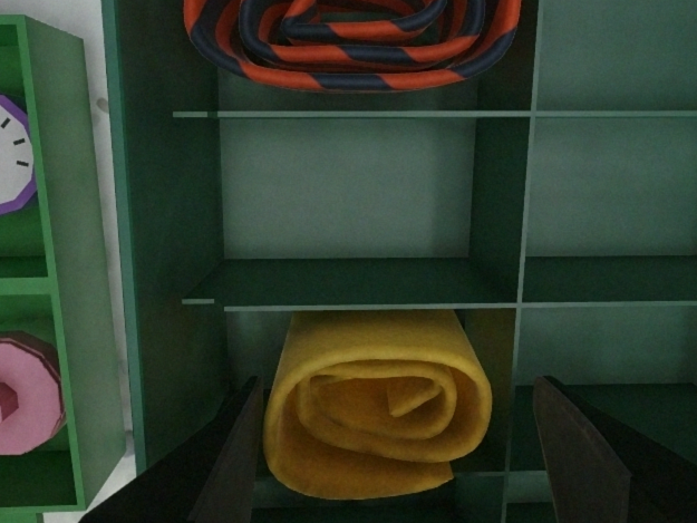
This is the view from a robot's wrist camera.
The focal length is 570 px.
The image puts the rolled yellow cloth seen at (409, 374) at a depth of eighteen centimetres.
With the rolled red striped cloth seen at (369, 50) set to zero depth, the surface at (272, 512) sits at ten centimetres.
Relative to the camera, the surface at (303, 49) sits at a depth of seventeen centimetres.
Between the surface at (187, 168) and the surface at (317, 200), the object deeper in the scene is the surface at (317, 200).
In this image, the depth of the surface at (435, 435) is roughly nineteen centimetres.
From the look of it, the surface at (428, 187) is twenty-four centimetres from the camera.
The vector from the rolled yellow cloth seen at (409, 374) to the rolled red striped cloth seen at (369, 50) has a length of ten centimetres.
